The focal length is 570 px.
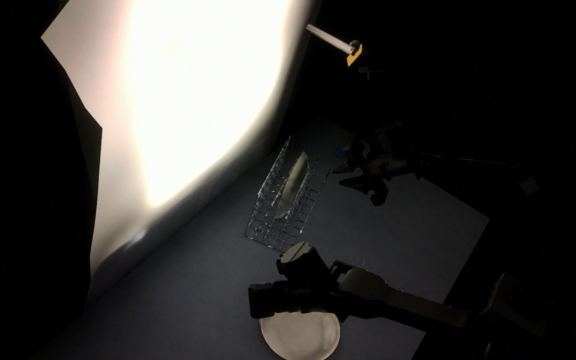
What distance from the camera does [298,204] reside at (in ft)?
4.93

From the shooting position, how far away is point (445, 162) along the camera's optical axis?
4.076 ft

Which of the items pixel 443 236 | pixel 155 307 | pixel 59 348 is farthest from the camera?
pixel 443 236

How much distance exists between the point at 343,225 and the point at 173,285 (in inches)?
18.59

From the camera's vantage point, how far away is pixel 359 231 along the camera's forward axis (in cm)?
148.6

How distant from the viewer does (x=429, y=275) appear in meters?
1.44

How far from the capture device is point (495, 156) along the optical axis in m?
1.22

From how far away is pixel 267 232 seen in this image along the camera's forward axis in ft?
4.64

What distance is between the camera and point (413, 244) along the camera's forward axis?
1.50 meters

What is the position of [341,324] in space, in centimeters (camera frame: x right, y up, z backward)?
(12.1, -32.4, -128.5)

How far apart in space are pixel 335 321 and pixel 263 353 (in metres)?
0.17

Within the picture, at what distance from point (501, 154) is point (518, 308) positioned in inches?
17.44

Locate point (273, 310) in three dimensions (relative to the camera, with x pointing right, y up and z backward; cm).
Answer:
(-2.6, -23.9, -104.3)

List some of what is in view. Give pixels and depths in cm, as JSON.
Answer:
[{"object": "silver wire rack", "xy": [267, 178], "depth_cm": 132.6}]

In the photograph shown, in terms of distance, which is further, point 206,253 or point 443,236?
point 443,236

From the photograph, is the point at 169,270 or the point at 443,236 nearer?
the point at 169,270

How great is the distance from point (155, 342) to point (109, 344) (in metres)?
0.09

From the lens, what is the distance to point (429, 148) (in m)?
1.26
